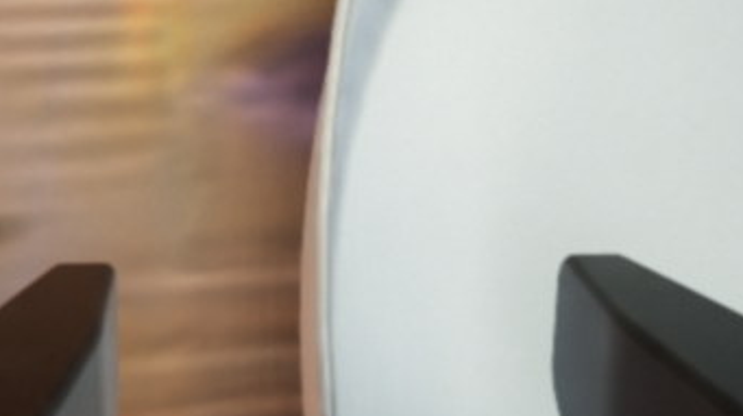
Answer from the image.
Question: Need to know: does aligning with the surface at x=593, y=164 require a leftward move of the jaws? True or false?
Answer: False.

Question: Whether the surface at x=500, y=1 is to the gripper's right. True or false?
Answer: True.

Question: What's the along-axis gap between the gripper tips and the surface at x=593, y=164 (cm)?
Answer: 5.3

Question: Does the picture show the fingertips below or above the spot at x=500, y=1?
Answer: Below.

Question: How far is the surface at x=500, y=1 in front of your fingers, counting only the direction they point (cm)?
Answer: 6.3

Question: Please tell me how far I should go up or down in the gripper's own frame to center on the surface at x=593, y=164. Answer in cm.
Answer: down 1.1

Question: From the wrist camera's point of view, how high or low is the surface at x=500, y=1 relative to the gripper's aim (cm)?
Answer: up 0.4

